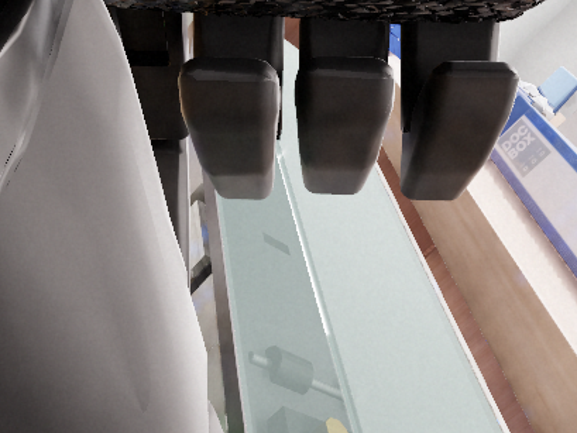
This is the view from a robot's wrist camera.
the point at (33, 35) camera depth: 45 millimeters
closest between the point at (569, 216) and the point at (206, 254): the point at (206, 254)
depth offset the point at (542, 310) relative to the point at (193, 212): -39 millimeters
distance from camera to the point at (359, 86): 94 millimeters
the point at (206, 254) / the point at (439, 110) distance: 133 millimeters
